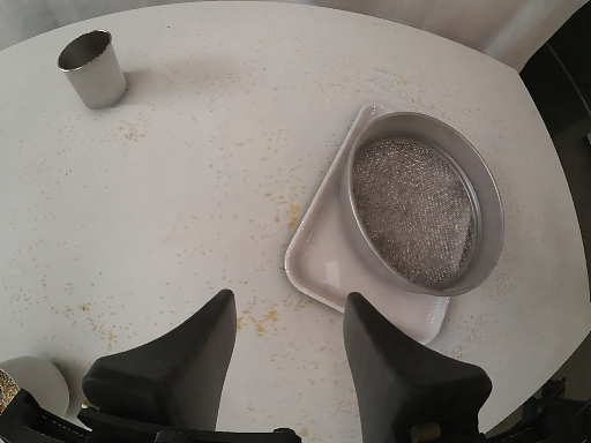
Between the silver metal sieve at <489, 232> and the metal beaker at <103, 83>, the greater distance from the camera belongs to the silver metal sieve.
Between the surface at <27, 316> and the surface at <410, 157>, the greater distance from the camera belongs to the surface at <410, 157>.
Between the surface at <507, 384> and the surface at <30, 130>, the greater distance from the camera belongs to the surface at <507, 384>.
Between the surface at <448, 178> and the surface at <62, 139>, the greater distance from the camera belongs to the surface at <448, 178>.
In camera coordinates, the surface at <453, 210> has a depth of 12.3 inches.
